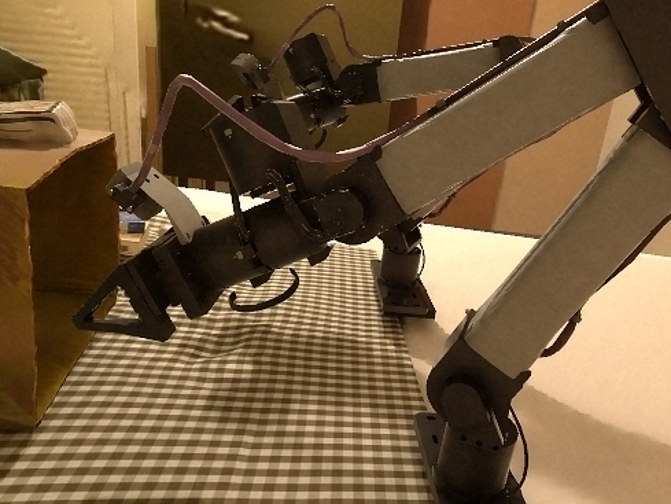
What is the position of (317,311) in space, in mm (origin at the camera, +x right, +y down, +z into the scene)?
(-22, 91, 858)

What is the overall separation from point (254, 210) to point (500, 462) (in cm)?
29.2

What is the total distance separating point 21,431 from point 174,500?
176 millimetres

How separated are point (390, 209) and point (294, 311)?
453mm

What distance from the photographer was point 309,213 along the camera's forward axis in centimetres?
43.6

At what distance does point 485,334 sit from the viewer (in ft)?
1.36

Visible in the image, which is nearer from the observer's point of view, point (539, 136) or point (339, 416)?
point (539, 136)

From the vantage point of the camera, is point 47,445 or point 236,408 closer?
point 47,445

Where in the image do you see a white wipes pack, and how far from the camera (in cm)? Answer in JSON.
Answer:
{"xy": [4, 125], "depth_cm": 61.5}

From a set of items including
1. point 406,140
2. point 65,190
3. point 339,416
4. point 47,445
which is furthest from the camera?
point 65,190

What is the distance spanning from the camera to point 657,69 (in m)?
0.32

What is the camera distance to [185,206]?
19.97 inches

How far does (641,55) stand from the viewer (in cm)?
31.9

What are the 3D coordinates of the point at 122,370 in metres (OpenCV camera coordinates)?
(-0.238, 0.137, 0.671)

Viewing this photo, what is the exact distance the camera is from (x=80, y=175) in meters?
0.77

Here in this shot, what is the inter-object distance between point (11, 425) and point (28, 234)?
0.613 feet

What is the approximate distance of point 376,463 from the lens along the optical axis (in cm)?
55.2

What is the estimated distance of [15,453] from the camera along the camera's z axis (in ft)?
1.74
